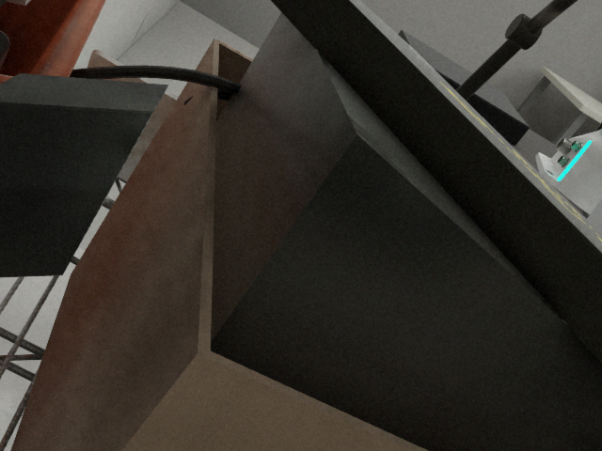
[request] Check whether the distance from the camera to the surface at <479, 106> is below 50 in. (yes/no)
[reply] No.
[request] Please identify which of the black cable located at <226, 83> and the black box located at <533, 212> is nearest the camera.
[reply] The black box.
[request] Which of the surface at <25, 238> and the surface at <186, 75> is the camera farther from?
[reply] The surface at <186, 75>.
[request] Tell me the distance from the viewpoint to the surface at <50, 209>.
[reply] Approximately 6.6 in.
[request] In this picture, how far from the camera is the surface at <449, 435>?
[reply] Approximately 9.8 in.
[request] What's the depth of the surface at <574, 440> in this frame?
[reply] Approximately 9.8 in.
